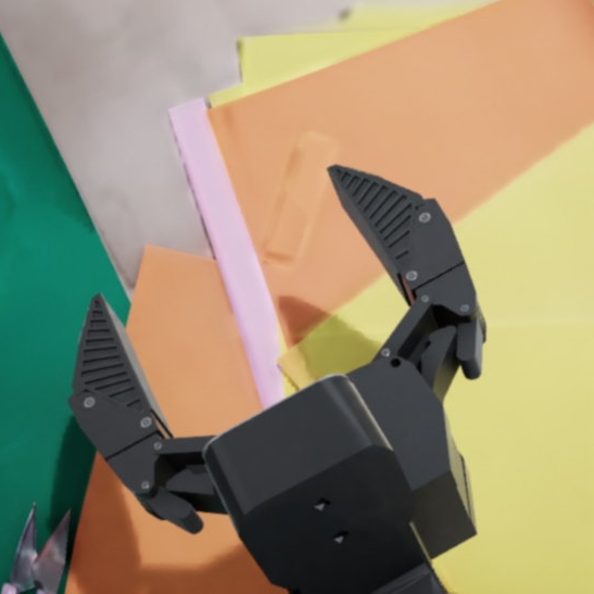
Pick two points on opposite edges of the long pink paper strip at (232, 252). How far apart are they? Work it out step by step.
Real size ≈ 2.0 cm
Edge pixels: (216, 258), (253, 246)
Apparent size = sqrt((253 - 216)^2 + (258 - 246)^2) = 39 px
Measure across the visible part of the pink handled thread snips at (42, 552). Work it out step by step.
Real size ≈ 2.6 cm
Edge pixels: (18, 546), (65, 559)
Apparent size = sqrt((65 - 18)^2 + (559 - 546)^2) = 49 px
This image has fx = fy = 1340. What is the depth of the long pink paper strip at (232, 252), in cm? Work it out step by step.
Distance = focal length * real size / apparent size = 1340 * 2.0 / 39 = 68.7 cm
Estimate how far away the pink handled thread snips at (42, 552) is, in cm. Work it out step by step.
Distance = focal length * real size / apparent size = 1340 * 2.6 / 49 = 71.1 cm
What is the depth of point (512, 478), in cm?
63.7
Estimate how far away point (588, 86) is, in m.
0.690
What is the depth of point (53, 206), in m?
0.727
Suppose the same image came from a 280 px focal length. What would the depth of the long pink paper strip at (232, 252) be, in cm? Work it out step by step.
Distance = focal length * real size / apparent size = 280 * 2.0 / 39 = 14.4 cm
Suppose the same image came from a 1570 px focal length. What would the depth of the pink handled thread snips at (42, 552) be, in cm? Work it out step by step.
Distance = focal length * real size / apparent size = 1570 * 2.6 / 49 = 83.3 cm
